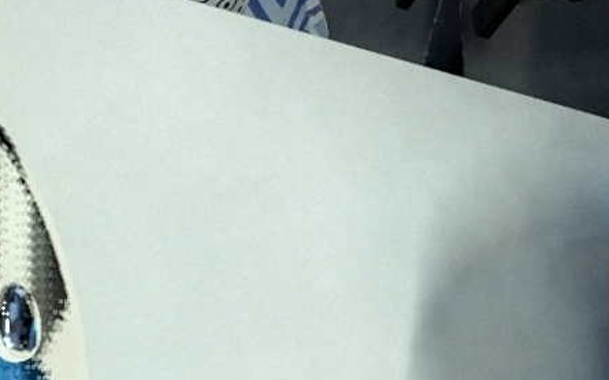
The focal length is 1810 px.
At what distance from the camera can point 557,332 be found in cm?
62.1

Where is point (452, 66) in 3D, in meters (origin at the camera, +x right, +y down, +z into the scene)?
(0.077, -0.064, 0.942)

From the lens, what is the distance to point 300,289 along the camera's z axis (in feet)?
1.981

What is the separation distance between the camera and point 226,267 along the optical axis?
0.601 meters

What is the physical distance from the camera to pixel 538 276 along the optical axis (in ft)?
2.085

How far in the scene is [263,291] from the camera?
0.599 metres

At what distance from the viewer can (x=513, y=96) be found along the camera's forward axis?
69.3 centimetres

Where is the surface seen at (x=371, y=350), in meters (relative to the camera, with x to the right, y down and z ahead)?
(0.022, 0.052, 0.595)

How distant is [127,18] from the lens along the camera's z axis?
0.666 m

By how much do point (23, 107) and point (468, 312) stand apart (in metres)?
0.168

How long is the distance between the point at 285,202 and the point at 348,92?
0.211 feet

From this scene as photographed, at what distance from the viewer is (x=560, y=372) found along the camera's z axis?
2.001 feet

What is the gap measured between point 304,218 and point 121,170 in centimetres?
6.5

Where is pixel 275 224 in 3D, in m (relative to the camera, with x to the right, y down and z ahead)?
(-0.010, 0.012, 0.619)

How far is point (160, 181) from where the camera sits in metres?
0.618

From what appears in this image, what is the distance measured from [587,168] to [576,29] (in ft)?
1.076

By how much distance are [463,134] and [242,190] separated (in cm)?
9.5
